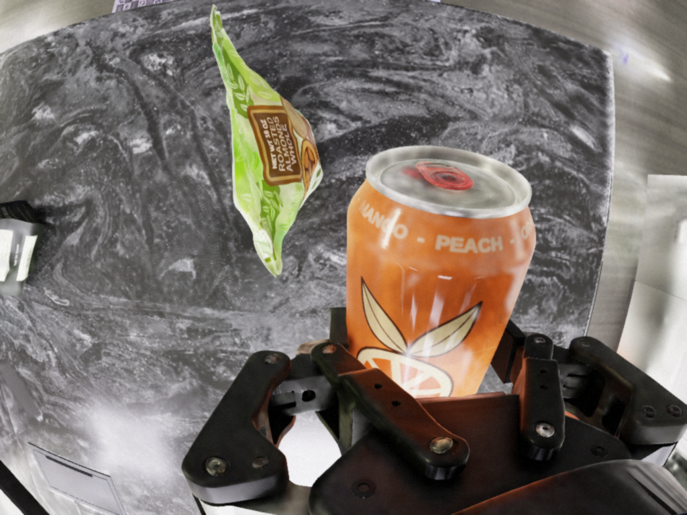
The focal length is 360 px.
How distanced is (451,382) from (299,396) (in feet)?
0.18

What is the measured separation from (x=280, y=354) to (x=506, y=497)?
3.49 inches

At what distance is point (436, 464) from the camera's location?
6.3cm

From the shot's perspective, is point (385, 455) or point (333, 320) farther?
point (333, 320)

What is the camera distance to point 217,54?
158 millimetres

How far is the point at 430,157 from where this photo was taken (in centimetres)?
13.1

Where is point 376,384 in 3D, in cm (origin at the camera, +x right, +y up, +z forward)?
(0.9, -3.4, 9.2)

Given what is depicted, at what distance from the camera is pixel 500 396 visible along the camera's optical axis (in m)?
0.09

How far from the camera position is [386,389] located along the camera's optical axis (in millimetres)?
89

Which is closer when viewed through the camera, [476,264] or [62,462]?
[476,264]

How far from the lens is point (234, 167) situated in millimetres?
164

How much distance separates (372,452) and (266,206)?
0.17 meters

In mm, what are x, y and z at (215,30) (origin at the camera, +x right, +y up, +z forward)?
(-71, 127, 162)

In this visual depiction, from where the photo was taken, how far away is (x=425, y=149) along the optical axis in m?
0.13

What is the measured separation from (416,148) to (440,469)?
0.11 m

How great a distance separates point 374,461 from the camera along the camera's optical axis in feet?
0.23

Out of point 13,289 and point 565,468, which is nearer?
point 565,468
